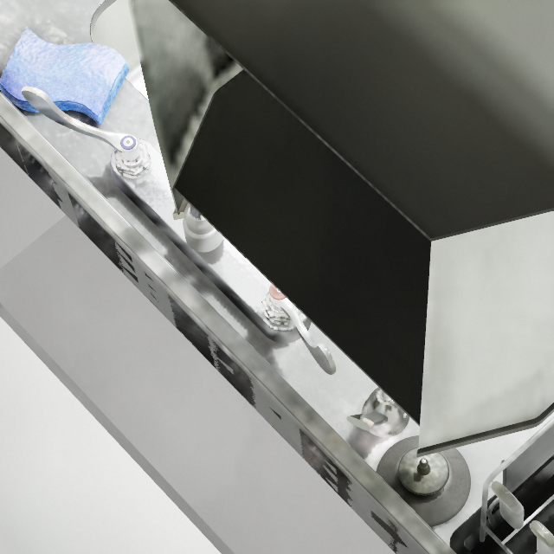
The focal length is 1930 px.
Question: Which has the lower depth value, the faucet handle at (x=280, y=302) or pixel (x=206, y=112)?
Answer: Pixel (x=206, y=112).

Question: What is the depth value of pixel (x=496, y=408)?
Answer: 1.31 metres.

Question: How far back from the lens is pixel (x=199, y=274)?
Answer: 1.77 metres.

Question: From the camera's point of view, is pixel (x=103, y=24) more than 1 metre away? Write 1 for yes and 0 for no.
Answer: 1

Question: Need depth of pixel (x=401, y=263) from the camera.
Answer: 1.36 metres.

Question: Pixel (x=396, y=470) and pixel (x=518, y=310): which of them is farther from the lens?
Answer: Pixel (x=396, y=470).

